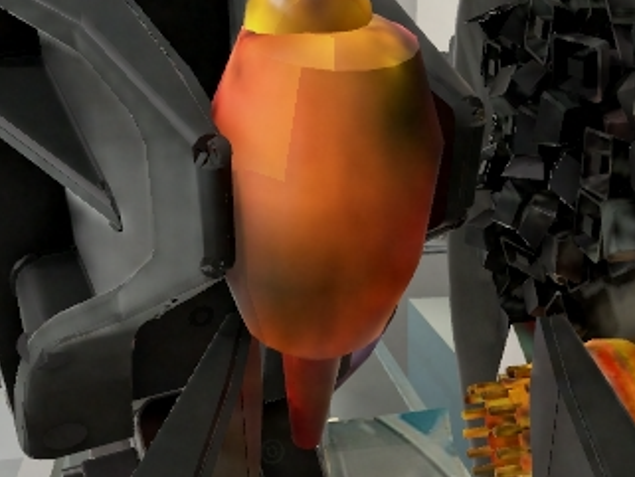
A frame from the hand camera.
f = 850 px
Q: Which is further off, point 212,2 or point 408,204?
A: Point 212,2
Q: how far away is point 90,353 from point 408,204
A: Approximately 8.6 cm
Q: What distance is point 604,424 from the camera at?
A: Approximately 7.4 cm
